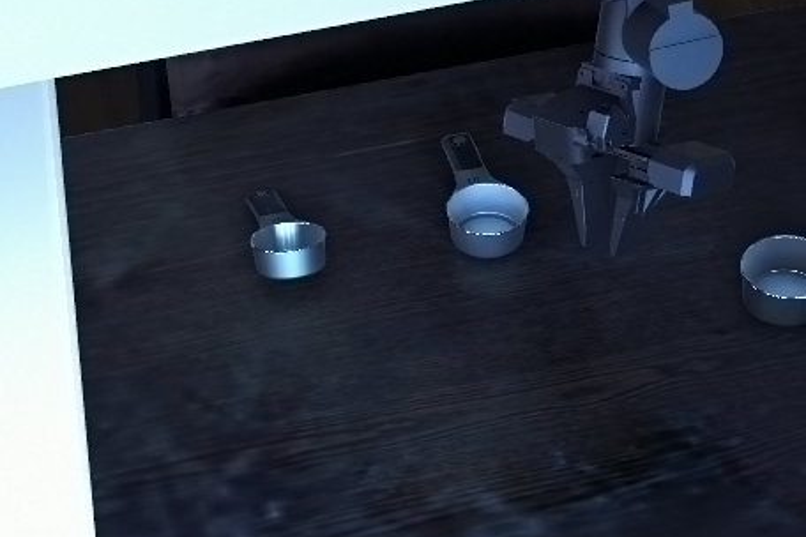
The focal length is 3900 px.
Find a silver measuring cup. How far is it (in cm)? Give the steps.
Pixel: (276, 234)
Endpoints: (251, 237), (325, 230)
Span in the image = √((325 - 251)² + (237 - 230)²) = 74 px
Physical span ≈ 5.8 cm
Distance from the camera = focal length × physical span / span in the image = 3900 × 5.8 / 74 = 305.7 cm
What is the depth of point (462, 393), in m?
2.968
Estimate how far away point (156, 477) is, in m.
2.915
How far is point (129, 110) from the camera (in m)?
4.442
